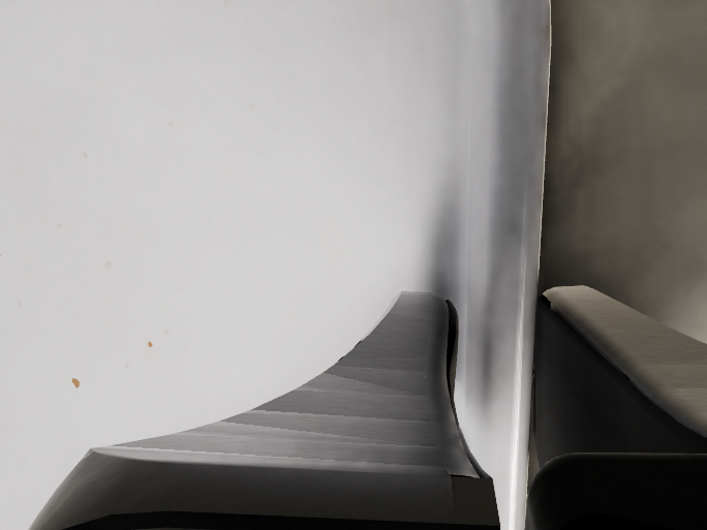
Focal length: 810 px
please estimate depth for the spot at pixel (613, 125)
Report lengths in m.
0.100 m.
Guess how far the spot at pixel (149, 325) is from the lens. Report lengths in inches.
5.9 in.
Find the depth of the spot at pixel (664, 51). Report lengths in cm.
9.4 cm.
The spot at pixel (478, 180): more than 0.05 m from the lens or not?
Yes.
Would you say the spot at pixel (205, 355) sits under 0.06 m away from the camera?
No.
